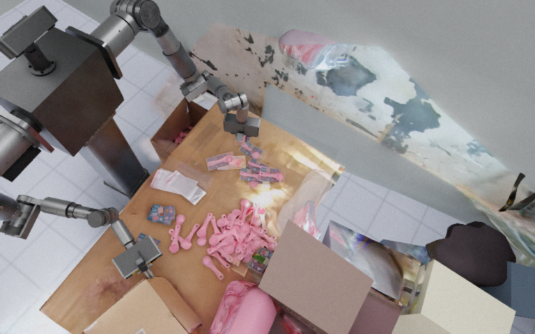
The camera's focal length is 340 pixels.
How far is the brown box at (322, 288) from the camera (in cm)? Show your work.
Real size ~ 31.8 cm
Opposite edges: (273, 253), (357, 313)
Size in pixels = sqrt((357 - 273)**2 + (313 - 253)**2) = 103 px
Depth = focal length * real size / size in pixels = 340 * 31.8 / 103 = 105.0 cm
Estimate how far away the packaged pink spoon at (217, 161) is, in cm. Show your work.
Real size ~ 13.0 cm
Opposite edges: (206, 164), (234, 157)
Size in pixels = sqrt((234 - 206)**2 + (164 - 157)**2) = 29 px
Depth = focal length * real size / size in pixels = 340 * 13.0 / 29 = 152.4 cm
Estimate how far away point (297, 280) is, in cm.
107.6
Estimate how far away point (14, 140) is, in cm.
93.7
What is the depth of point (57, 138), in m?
1.024
